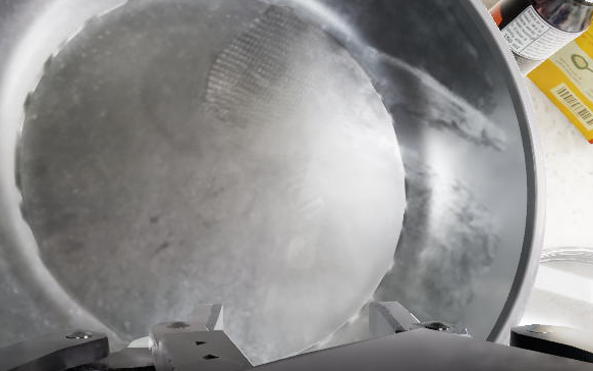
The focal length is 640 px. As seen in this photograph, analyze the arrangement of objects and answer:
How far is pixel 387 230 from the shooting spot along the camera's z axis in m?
0.323

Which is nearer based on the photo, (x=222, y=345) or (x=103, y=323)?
(x=222, y=345)

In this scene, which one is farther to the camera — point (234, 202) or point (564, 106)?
point (564, 106)

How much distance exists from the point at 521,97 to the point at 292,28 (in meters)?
0.121

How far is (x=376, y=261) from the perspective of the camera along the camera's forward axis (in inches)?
12.45

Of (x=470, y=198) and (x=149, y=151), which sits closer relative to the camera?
(x=149, y=151)

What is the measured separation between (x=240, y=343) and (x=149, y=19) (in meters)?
0.163

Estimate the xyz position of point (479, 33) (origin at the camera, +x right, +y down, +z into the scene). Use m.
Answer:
(0.090, -0.075, 0.317)

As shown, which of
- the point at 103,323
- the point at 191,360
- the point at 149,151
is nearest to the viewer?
the point at 191,360

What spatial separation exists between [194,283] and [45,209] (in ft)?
0.236

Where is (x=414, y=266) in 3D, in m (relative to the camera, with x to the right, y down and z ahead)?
(0.057, 0.040, 0.317)

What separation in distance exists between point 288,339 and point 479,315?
83mm

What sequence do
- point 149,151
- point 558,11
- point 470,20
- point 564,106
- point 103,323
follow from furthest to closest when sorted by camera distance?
point 564,106 → point 558,11 → point 470,20 → point 149,151 → point 103,323

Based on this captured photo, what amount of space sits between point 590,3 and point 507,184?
0.469ft

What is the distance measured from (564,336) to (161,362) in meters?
0.075

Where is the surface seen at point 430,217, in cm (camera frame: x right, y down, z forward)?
(6.7, 1.6, 32.7)

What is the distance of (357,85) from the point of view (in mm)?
343

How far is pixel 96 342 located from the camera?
0.120 metres

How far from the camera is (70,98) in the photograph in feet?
0.944

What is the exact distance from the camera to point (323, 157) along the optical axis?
32.3cm

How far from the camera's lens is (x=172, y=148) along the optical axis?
0.976ft

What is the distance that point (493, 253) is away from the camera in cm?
29.6

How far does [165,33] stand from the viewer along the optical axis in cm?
31.4
